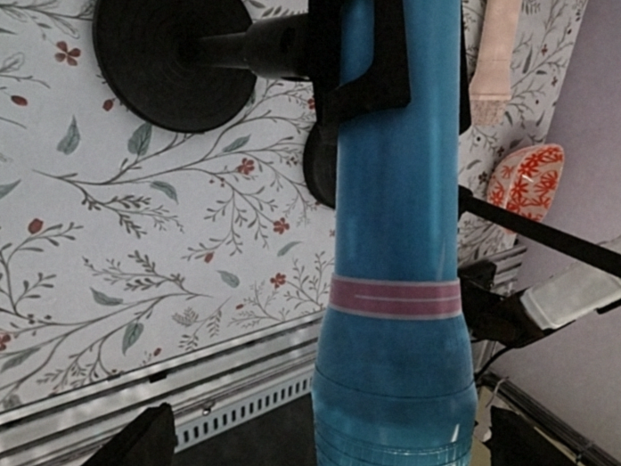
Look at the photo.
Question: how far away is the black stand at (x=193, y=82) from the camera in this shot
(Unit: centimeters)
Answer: Approximately 27.0 centimeters.

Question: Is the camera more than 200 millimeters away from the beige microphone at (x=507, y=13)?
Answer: Yep

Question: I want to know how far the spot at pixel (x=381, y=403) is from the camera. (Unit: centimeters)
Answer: 8.6 centimeters.

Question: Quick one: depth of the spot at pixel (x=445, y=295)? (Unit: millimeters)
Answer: Maybe 92 millimeters.

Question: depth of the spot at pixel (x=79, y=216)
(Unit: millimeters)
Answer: Around 280 millimeters.

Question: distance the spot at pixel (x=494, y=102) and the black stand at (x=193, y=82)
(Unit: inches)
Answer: Approximately 13.1 inches.

